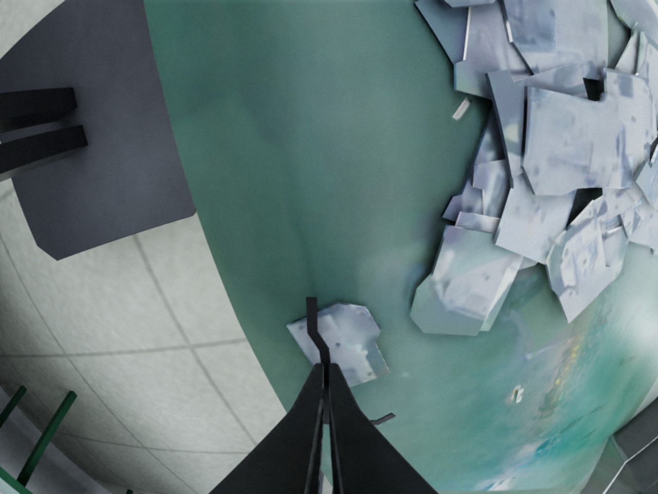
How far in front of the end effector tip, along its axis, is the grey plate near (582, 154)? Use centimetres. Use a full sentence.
The approach depth from the fingertips to the grey plate near (582, 154) is about 1.0 centimetres.
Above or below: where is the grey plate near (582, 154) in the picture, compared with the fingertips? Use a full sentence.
In the picture, the grey plate near (582, 154) is above the fingertips.
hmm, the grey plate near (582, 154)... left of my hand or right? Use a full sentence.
The grey plate near (582, 154) is positioned to the gripper's right.
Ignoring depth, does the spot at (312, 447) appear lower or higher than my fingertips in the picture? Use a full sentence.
The spot at (312, 447) is lower in the picture.
